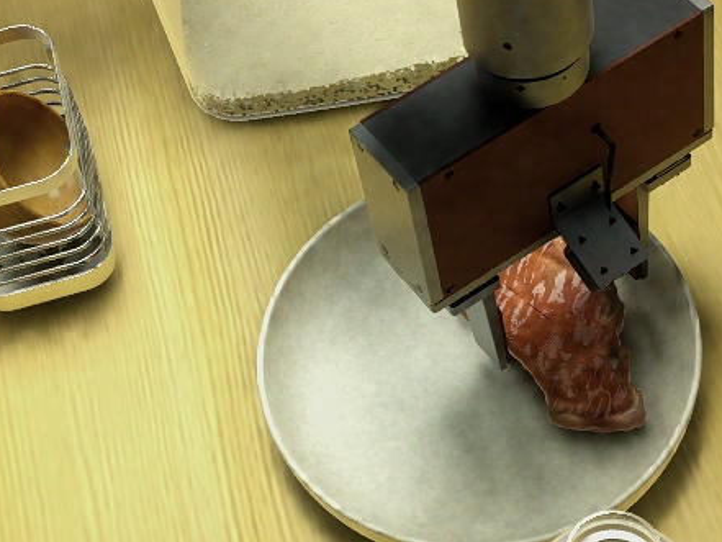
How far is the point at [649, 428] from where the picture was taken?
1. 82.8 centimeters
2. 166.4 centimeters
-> 1
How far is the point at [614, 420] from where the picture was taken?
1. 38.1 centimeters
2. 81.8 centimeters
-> 2
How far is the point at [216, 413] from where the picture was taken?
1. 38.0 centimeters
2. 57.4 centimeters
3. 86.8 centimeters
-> 3
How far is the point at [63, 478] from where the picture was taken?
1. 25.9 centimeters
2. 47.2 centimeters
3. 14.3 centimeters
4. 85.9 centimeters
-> 4
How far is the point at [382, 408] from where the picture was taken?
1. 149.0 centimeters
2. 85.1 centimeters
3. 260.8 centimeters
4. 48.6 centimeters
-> 2
